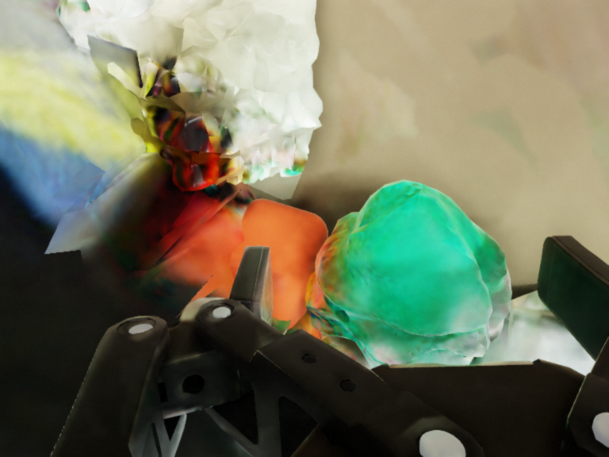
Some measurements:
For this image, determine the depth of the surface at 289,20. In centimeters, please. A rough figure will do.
The range from the camera to the surface at 289,20 is 15 cm.
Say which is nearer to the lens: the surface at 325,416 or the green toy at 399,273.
Looking at the surface at 325,416 and the green toy at 399,273, the camera sits closer to the surface at 325,416.
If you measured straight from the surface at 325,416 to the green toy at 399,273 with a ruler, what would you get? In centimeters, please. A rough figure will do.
As the crow flies, the surface at 325,416 to the green toy at 399,273 is 7 cm.
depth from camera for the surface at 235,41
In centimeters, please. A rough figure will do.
From the look of it, the surface at 235,41 is 15 cm from the camera.
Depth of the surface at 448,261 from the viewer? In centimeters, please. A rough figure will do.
The surface at 448,261 appears at a camera distance of 15 cm.
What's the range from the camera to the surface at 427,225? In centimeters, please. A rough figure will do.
The surface at 427,225 is at a depth of 14 cm.
